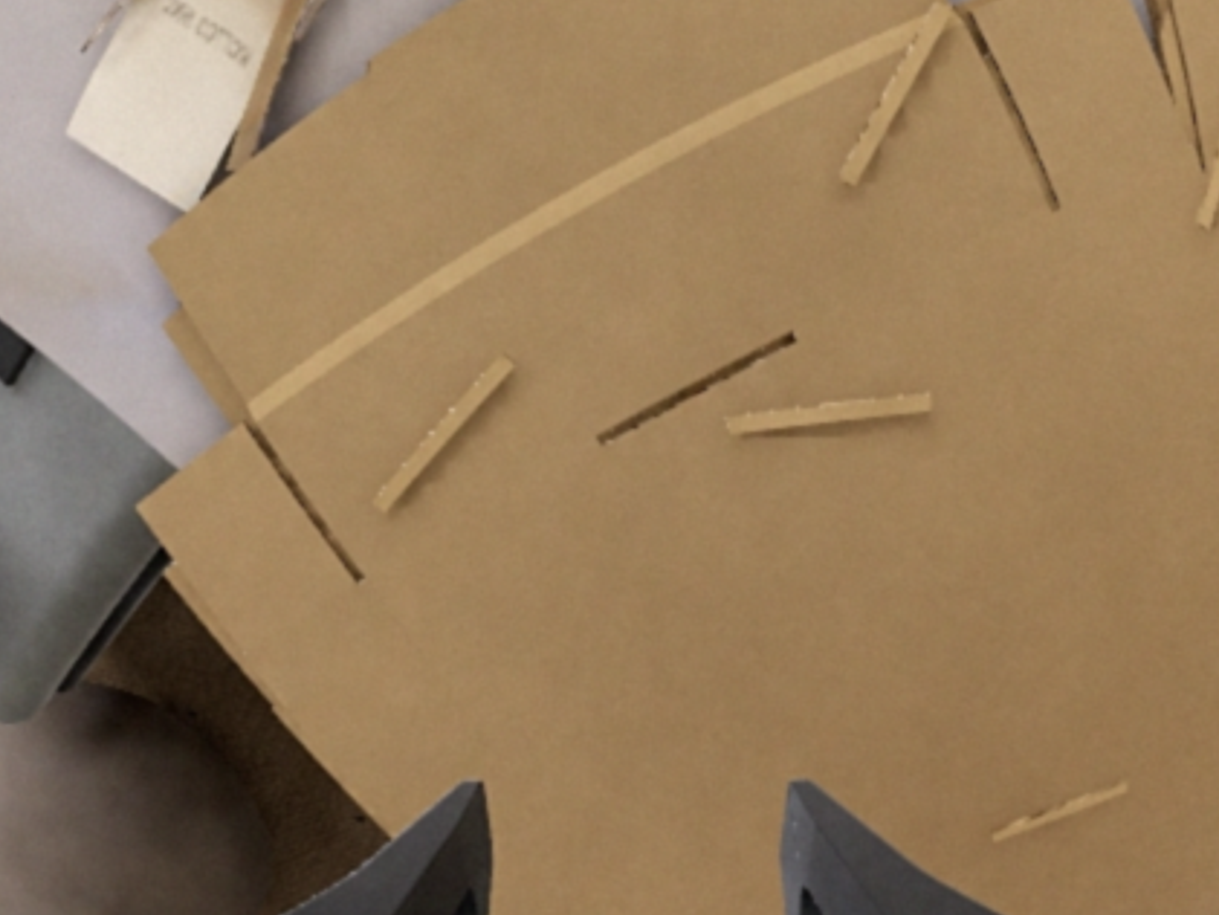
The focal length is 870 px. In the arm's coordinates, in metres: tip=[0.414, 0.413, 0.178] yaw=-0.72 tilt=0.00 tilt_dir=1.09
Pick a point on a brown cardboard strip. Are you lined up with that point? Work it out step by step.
Brown cardboard strip: pixel (875, 128)
Where the gripper would land: (632, 512)
Gap right in the image ≈ 0.054 m
Gap up in the image ≈ 0.096 m
Image right, in the arm's axes = (cos(yaw), sin(yaw)) = (cos(-0.72), sin(-0.72)) = (0.752, -0.659)
Image up, in the arm's axes = (-sin(yaw), cos(yaw)) = (0.659, 0.752)
Move = gap right × image right + gap up × image up = 0.054 × (0.752, -0.659) + 0.096 × (0.659, 0.752) = (0.104, 0.037) m
New position = tip + move = (0.414, 0.413) + (0.104, 0.037) = (0.518, 0.450) m
Distance to move = √(0.104² + 0.037²) = 0.110 m
Lined up (within 0.02 m)? 0.110 ≥ 0.02, so no
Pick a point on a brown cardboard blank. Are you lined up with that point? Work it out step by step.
Brown cardboard blank: pixel (505, 180)
Where the gripper would land: (632, 512)
Gap right in the image ≈ -0.029 m
Gap up in the image ≈ 0.082 m
Image right, in the arm's axes = (cos(yaw), sin(yaw)) = (cos(-0.72), sin(-0.72)) = (0.752, -0.659)
Image up, in the arm's axes = (-sin(yaw), cos(yaw)) = (0.659, 0.752)
Move = gap right × image right + gap up × image up = -0.029 × (0.752, -0.659) + 0.082 × (0.659, 0.752) = (0.032, 0.081) m
New position = tip + move = (0.414, 0.413) + (0.032, 0.081) = (0.446, 0.494) m
Distance to move = √(0.032² + 0.081²) = 0.087 m
Lined up (within 0.02 m)? 0.087 ≥ 0.02, so no
